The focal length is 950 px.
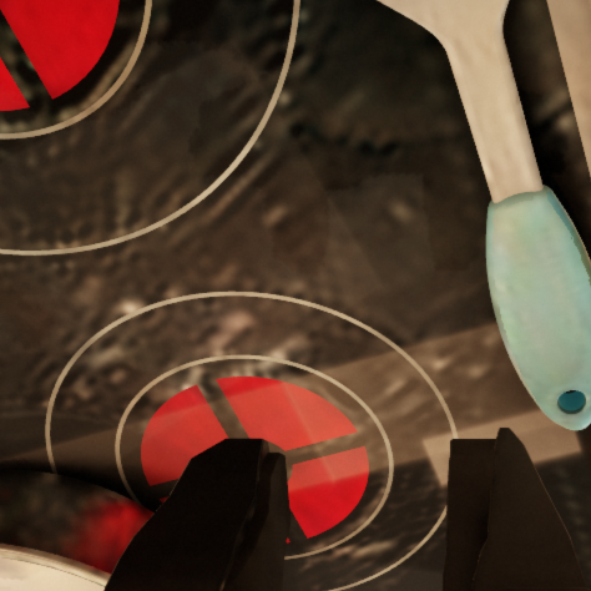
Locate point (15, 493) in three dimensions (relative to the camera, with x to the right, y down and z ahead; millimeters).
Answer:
(-58, 42, 206)

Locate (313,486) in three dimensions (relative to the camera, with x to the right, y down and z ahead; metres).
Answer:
(0.004, 0.043, 0.214)

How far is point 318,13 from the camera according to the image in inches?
6.17

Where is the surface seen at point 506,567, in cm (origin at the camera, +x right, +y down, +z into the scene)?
(2.7, 3.5, 11.7)

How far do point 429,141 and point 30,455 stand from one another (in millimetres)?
114

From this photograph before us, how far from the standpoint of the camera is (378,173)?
17.1cm

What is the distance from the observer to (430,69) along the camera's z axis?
0.160 m

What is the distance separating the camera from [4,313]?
19.5cm

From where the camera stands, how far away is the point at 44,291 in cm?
19.2

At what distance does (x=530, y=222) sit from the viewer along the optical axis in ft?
0.534

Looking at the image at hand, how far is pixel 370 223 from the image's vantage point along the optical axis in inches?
6.94

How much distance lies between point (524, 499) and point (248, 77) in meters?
0.084

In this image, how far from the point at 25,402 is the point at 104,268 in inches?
1.56

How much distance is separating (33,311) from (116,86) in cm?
5.2

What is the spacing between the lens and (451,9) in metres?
0.150

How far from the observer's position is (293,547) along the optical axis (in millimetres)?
225
